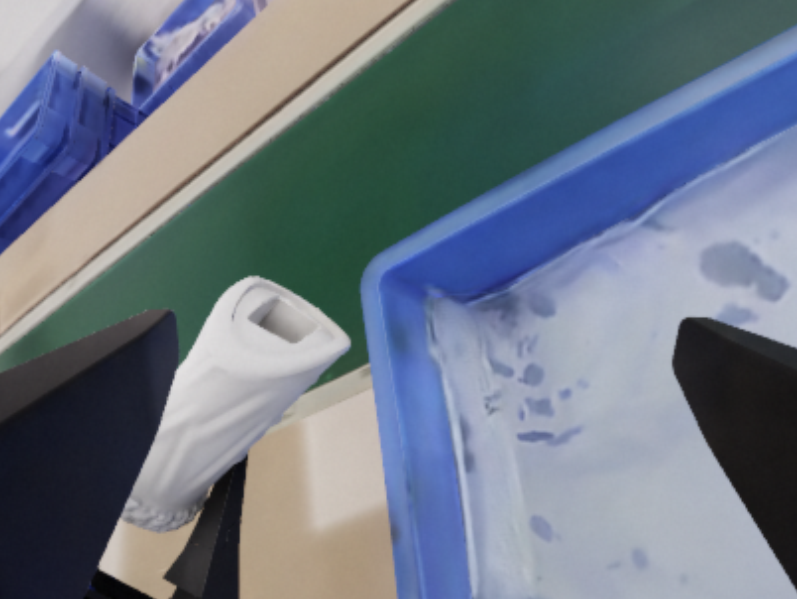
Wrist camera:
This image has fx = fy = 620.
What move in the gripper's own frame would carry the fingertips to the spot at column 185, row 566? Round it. 10 cm left; 20 cm down; 13 cm forward
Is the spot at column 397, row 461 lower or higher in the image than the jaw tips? lower
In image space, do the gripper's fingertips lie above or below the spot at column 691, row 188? below
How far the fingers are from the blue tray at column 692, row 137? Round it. 33 cm
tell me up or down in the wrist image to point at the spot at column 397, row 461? down
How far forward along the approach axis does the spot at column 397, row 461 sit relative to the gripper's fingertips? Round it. 22 cm
